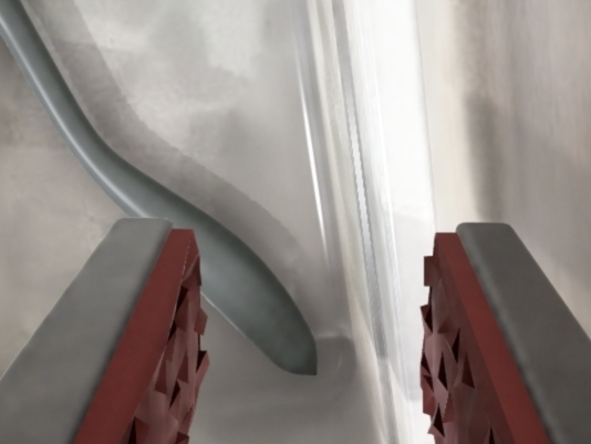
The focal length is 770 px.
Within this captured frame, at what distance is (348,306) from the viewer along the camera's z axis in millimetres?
279

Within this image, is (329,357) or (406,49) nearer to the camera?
(406,49)

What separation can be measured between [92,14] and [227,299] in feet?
0.344

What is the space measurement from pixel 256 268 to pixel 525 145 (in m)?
0.099

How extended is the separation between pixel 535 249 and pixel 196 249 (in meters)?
0.176

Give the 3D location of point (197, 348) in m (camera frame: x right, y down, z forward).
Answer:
(-0.009, 0.012, 0.075)

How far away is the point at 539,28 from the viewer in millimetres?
195

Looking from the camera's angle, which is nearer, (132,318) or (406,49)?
(132,318)

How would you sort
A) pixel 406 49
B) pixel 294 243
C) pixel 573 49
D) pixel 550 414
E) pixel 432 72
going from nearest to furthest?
pixel 550 414, pixel 406 49, pixel 573 49, pixel 432 72, pixel 294 243

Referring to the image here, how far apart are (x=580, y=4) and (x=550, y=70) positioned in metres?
0.026

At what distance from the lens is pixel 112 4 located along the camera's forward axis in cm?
25.6

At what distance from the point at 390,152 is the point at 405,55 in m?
0.019

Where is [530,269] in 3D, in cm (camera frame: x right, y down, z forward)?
(1.9, 0.4, 6.2)

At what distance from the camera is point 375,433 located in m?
0.240

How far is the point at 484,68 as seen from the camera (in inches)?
9.45

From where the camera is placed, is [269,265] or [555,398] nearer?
[555,398]

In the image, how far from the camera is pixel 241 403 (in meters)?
0.297

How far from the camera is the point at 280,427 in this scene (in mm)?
285

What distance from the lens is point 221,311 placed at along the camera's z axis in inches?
10.53

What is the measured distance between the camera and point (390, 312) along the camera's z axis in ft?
0.559

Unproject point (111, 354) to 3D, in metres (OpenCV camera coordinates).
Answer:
(-0.012, 0.009, 0.051)

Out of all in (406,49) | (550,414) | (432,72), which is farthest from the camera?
(432,72)

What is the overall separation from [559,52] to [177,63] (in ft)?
0.427
